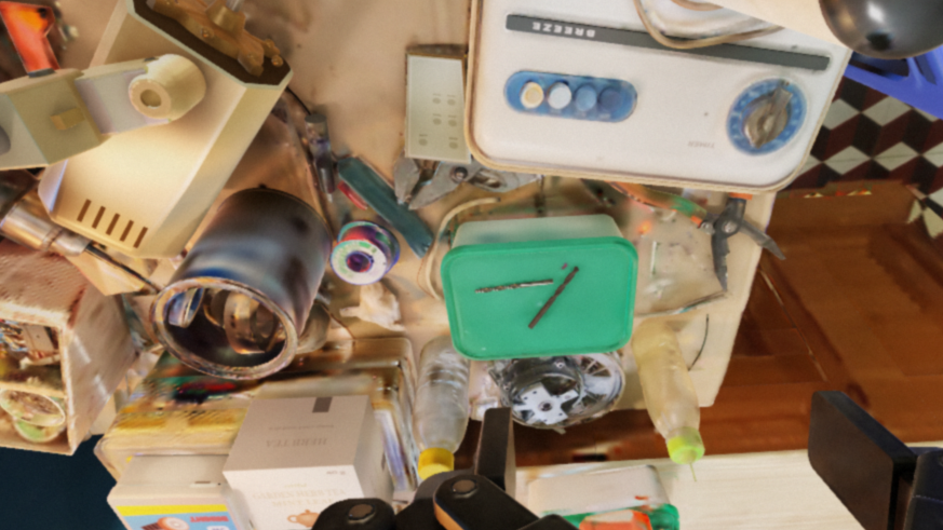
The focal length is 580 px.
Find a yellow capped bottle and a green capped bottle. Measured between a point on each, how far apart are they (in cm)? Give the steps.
Yellow capped bottle: pixel (445, 389), depth ≈ 56.3 cm
Green capped bottle: pixel (659, 348), depth ≈ 59.9 cm
Offset in the image plane ≈ 21.7 cm
Depth offset = 59.9 − 56.3 = 3.6 cm
Total distance = √(offset in the image plane² + depth offset²) = √(21.7² + 3.6²) = 22.0 cm
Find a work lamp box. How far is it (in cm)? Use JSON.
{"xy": [197, 484], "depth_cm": 49.0}
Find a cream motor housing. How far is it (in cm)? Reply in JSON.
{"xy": [165, 161], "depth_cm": 35.7}
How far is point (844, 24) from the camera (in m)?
0.184
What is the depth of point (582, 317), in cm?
53.9
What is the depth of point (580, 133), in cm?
43.6
